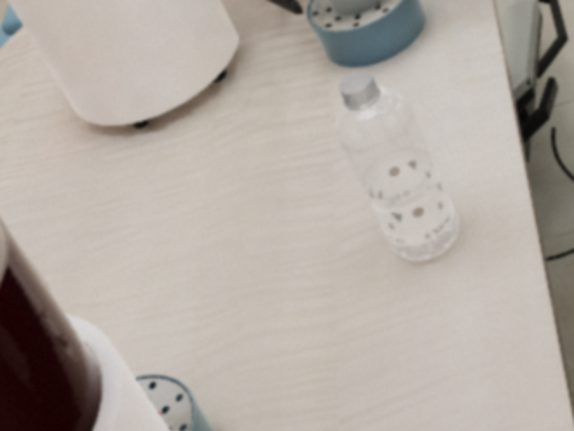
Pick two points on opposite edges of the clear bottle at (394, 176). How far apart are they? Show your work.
Physical size ≈ 6.0 cm
Edges: (366, 191), (430, 159)
Apparent size = √((430 − 366)² + (191 − 159)²) = 72 px
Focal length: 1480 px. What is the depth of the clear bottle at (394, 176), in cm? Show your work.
Depth = focal length × physical size / apparent size = 1480 × 6.0 / 72 = 123.3 cm
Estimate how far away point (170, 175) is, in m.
1.523
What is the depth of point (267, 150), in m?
1.492
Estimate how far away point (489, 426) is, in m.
1.115
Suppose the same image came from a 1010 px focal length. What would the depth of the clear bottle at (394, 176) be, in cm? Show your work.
Depth = focal length × physical size / apparent size = 1010 × 6.0 / 72 = 84.2 cm
